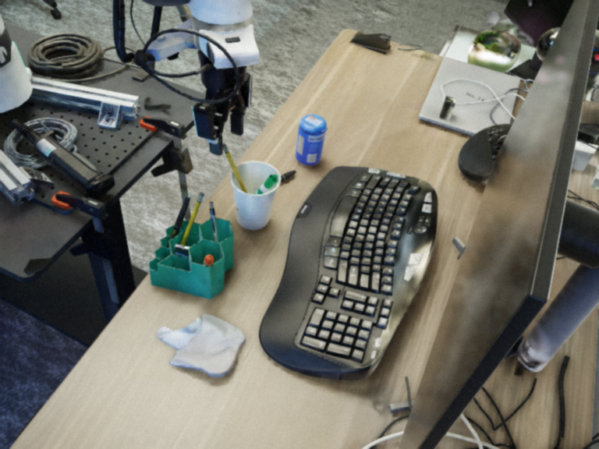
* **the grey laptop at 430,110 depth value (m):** 1.348
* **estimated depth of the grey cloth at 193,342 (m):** 0.872
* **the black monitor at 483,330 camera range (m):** 0.456
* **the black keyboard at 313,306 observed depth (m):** 0.910
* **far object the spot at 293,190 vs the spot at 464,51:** spot at 464,51
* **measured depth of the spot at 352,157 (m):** 1.228
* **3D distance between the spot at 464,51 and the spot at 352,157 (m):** 1.026
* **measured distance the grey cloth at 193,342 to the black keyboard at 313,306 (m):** 0.197
